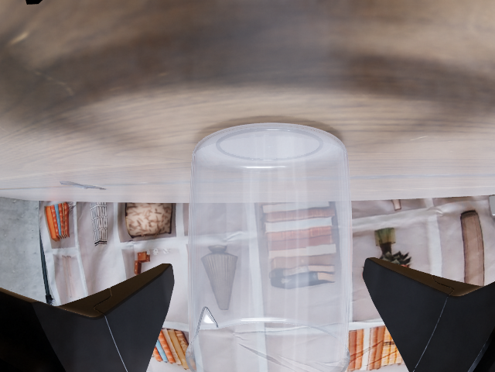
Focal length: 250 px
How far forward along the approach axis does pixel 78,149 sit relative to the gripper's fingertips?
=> Roughly 2.0 cm
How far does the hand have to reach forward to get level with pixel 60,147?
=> Roughly 1.3 cm
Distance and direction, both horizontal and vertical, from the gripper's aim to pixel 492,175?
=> 22.9 cm to the right; 3.8 cm up
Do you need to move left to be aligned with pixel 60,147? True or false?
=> True
